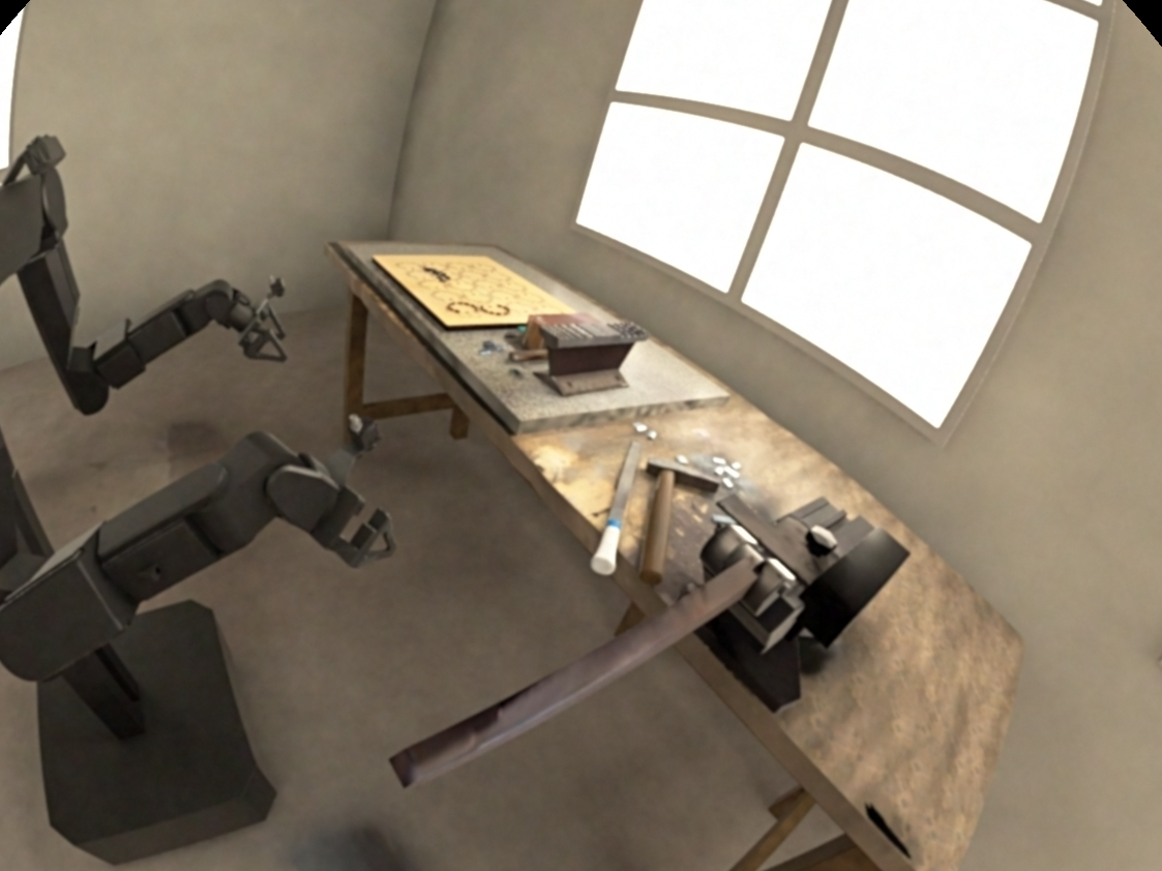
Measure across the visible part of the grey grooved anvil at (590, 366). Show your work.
Actual size ≈ 13.6 cm
Endpoints: (589, 323), (592, 393)
Size in pixels = √((592 - 589)² + (393 - 323)²) = 70 px
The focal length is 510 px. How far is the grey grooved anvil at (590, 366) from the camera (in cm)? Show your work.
Distance from the camera = focal length × actual size / size in pixels = 510 × 13.6 / 70 = 99.1 cm
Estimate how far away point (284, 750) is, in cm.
112.2
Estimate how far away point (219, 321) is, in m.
0.731
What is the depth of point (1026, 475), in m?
0.823
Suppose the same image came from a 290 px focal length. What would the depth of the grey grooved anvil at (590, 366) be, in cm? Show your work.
Distance from the camera = focal length × actual size / size in pixels = 290 × 13.6 / 70 = 56.3 cm
